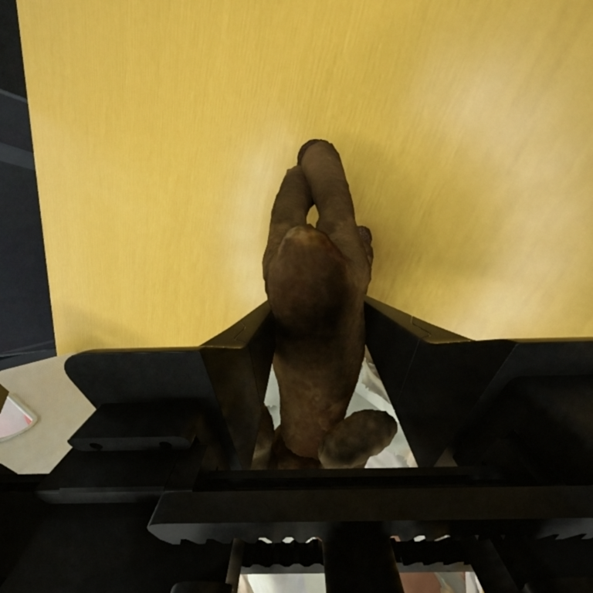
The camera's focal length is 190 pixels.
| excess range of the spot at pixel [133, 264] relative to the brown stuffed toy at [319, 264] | 21 cm |
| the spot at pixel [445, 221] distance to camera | 14 cm |
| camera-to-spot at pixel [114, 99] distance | 23 cm |
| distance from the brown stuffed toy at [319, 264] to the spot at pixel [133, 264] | 32 cm |
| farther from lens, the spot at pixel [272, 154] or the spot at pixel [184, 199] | the spot at pixel [184, 199] |
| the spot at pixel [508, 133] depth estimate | 12 cm |
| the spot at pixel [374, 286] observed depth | 16 cm |
